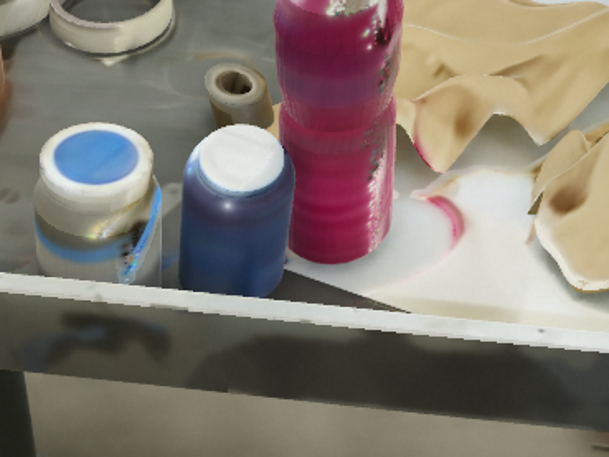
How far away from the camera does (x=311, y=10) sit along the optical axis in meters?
1.217

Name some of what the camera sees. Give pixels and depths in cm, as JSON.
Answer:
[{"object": "crumpled brown sheet", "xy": [441, 94], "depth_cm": 139.7}]

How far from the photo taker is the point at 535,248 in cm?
137.5

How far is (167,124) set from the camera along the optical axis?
147.0 centimetres

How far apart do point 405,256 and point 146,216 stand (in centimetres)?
18.7

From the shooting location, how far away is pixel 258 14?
1559mm

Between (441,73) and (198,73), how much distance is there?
0.596 feet

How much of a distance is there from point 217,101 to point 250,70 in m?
0.042

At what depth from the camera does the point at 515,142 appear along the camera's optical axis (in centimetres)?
145.0

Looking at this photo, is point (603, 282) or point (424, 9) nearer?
point (603, 282)

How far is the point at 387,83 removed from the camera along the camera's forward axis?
4.168 feet

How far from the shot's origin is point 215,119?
1.458 m

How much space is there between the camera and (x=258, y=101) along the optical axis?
144.0 centimetres

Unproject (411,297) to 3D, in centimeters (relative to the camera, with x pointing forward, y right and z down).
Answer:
(134.3, 7.0, 4.5)

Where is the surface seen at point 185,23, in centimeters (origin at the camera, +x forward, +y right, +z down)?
(155.1, -9.0, -15.5)

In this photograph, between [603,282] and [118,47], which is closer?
[603,282]

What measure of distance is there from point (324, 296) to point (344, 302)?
0.047 feet

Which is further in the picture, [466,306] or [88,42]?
[88,42]
